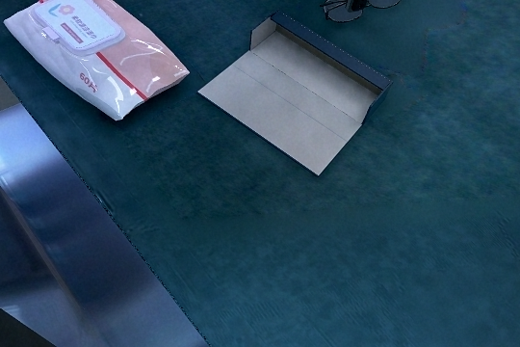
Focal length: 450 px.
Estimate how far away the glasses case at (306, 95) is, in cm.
50.3
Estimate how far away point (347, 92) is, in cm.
49.9
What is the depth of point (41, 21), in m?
0.416
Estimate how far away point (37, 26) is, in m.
0.415
